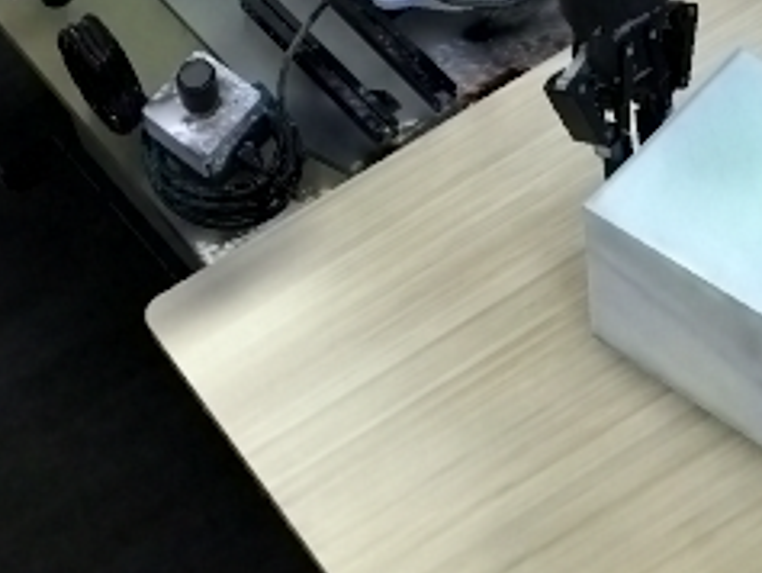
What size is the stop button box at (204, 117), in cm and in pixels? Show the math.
Actual size ≈ 10.7 cm
Edge pixels: (164, 85), (263, 164)
Size in pixels = sqrt((263 - 164)^2 + (164 - 85)^2) = 127 px
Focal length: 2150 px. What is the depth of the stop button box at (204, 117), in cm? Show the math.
Distance from the camera = focal length * actual size / size in pixels = 2150 * 10.7 / 127 = 181.1 cm
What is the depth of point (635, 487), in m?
1.491
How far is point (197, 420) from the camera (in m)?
2.712
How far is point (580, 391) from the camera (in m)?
1.537
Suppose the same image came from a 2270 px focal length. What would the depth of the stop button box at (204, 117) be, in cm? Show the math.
Distance from the camera = focal length * actual size / size in pixels = 2270 * 10.7 / 127 = 191.3 cm
